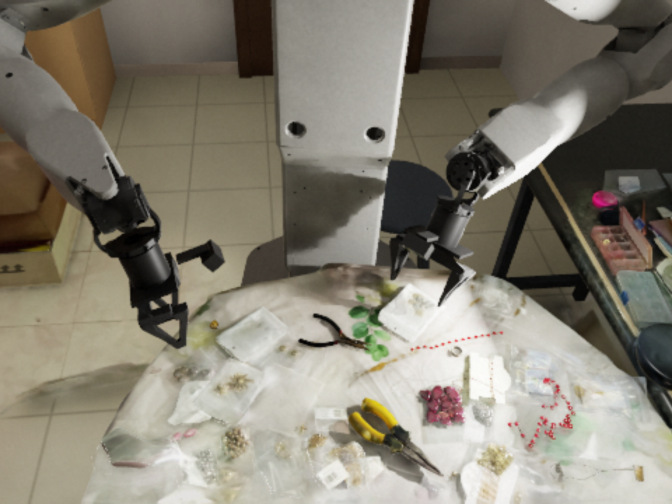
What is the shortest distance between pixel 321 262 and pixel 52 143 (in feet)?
1.858

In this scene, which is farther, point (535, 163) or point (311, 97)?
point (535, 163)

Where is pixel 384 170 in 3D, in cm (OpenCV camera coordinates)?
(8.3, -14.1, 102.9)

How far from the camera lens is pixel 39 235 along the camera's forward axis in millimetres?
1945

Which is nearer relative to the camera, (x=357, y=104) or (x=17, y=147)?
(x=357, y=104)

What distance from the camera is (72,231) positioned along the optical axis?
2177 millimetres

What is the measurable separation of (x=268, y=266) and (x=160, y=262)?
2.619ft

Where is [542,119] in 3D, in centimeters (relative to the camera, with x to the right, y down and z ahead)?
(32.2, -20.7, 94.3)

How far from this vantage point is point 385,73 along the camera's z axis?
0.837m

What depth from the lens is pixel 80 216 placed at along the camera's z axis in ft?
7.532

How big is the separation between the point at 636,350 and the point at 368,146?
0.558 m

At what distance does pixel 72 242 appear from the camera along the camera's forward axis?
2178mm

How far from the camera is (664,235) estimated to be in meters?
1.205

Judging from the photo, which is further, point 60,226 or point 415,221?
point 60,226

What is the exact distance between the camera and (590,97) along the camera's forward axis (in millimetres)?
967

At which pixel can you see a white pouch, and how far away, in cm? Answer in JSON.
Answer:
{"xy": [266, 325], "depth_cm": 99.6}

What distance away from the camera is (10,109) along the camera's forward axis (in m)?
0.822

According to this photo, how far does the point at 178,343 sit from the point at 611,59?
2.731 ft
